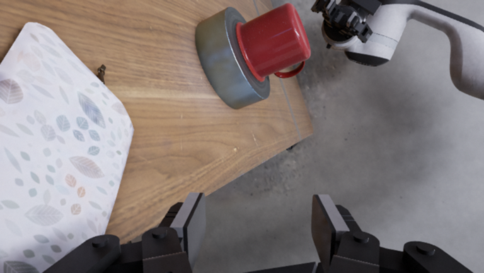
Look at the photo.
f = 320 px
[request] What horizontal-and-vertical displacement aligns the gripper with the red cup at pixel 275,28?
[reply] 2.2 centimetres to the right / 11.7 centimetres up
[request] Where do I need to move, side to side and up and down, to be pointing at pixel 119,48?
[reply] 12.4 centimetres to the left / 8.4 centimetres up
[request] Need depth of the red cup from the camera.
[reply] 40.9 centimetres
